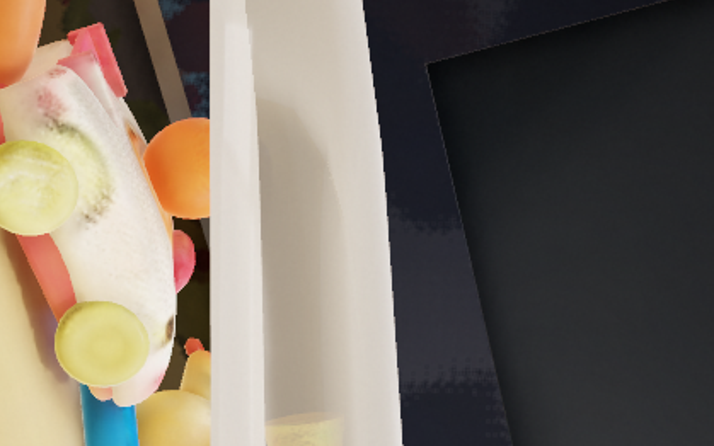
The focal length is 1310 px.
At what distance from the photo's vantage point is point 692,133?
0.447m

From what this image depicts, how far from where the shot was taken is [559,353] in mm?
472

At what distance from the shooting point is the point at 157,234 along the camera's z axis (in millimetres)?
328

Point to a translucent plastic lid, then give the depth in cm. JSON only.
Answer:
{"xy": [310, 68], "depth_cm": 8.9}

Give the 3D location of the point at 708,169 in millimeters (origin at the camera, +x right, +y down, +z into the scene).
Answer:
(119, -18, 453)

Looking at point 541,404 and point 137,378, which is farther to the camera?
point 541,404

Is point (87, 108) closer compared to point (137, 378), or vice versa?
point (87, 108)

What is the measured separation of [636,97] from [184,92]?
0.150m

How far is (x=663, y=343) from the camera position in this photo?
475mm

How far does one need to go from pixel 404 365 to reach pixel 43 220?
0.589 feet

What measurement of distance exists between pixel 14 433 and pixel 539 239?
0.218m

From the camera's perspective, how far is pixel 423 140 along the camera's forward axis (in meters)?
0.431

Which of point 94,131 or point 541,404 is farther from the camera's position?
point 541,404

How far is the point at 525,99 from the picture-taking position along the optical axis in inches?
17.20

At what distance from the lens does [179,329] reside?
1.514 ft

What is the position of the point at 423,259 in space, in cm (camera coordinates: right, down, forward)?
(2.2, 1.2, 44.6)

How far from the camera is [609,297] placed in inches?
18.35

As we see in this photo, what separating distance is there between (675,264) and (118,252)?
22.1 cm
